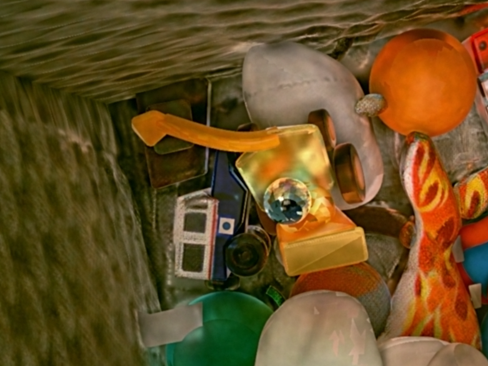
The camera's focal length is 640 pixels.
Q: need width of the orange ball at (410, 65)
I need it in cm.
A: My estimate is 7.5 cm.
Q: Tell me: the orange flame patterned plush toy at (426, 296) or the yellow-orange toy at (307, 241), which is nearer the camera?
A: the yellow-orange toy
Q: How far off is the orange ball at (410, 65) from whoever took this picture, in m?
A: Looks like 0.434 m.
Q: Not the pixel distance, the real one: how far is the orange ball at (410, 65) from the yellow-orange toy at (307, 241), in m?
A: About 0.141 m.
